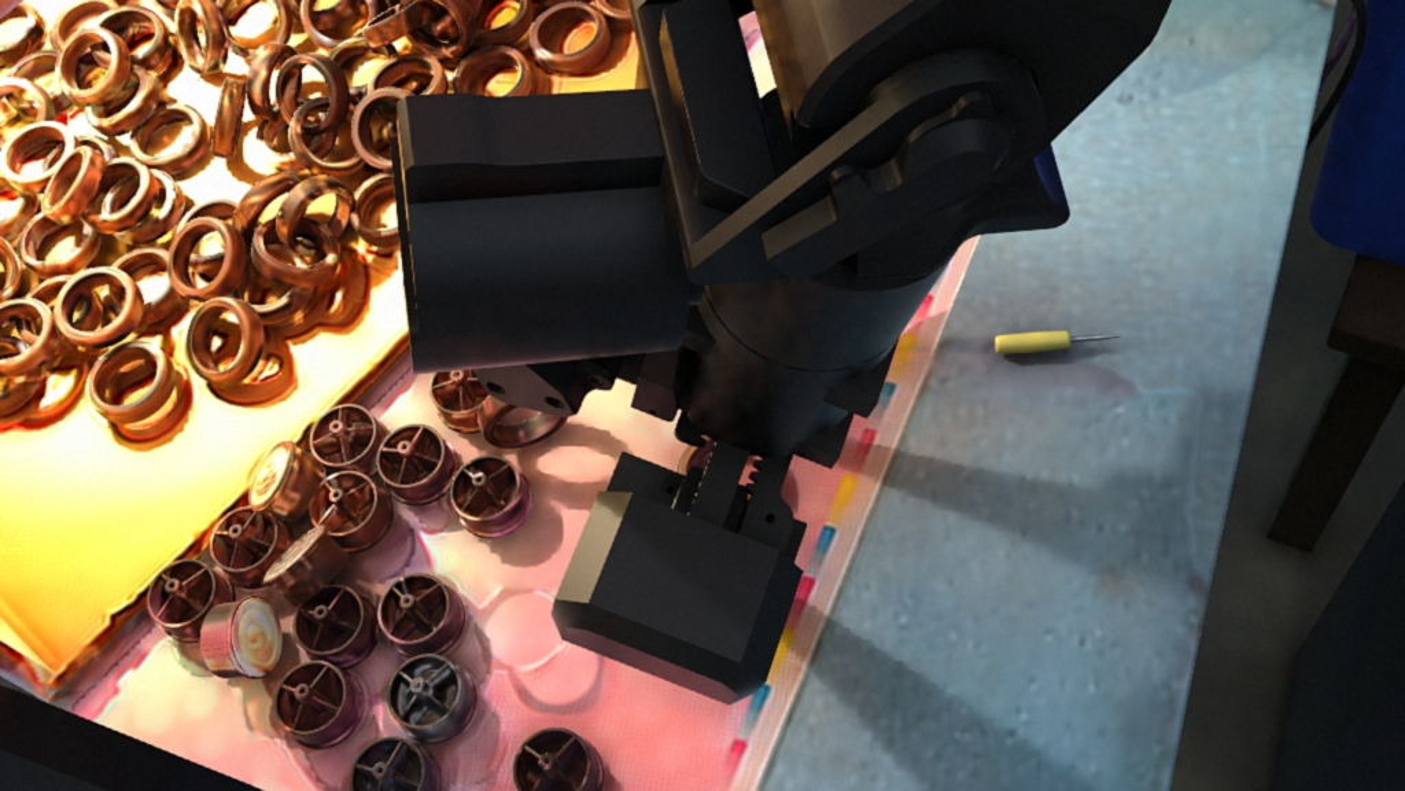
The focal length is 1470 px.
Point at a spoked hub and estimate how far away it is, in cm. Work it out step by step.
Location: (502, 503)
Edges: (461, 468), (519, 527)
Size in the image = sqrt((519 - 461)**2 + (527 - 468)**2) = 83 px
Actual size ~ 3.0 cm
Depth = focal length * actual size / size in the image = 1470 * 3.0 / 83 = 53.1 cm
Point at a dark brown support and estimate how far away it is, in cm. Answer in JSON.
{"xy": [1379, 378], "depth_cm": 91.0}
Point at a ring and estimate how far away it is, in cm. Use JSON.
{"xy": [338, 80], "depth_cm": 59.1}
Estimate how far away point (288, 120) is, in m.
0.60
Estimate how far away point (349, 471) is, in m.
0.53
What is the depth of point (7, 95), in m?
0.65
